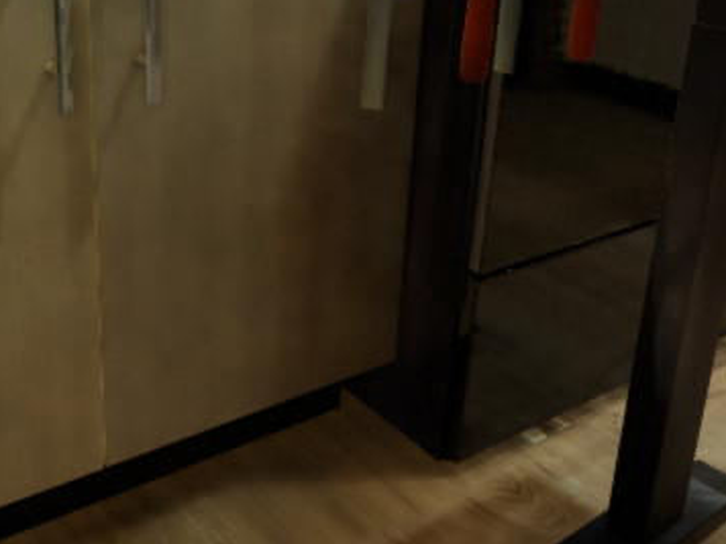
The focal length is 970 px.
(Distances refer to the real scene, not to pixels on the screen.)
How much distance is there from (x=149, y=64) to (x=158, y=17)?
44 mm

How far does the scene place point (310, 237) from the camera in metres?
1.121

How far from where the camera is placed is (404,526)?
1175 millimetres

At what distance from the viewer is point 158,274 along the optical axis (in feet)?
3.303

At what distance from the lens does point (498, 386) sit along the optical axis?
1248 millimetres

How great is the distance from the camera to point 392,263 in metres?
1.225

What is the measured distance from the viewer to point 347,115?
108.6 centimetres

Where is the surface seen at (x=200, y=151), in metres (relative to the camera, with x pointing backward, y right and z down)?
(-0.982, -0.165, -0.123)

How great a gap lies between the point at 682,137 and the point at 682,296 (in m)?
0.152

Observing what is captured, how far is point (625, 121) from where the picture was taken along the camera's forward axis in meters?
1.203

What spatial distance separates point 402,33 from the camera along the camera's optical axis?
3.578ft

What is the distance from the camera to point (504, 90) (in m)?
1.043

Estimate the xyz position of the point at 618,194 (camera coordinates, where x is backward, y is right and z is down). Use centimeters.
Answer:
(-125.6, 33.0, -10.1)

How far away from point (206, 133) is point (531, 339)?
1.690 feet

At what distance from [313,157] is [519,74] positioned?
244 millimetres

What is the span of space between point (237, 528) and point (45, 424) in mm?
276

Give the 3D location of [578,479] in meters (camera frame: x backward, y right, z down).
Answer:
(-1.275, 0.273, 0.261)
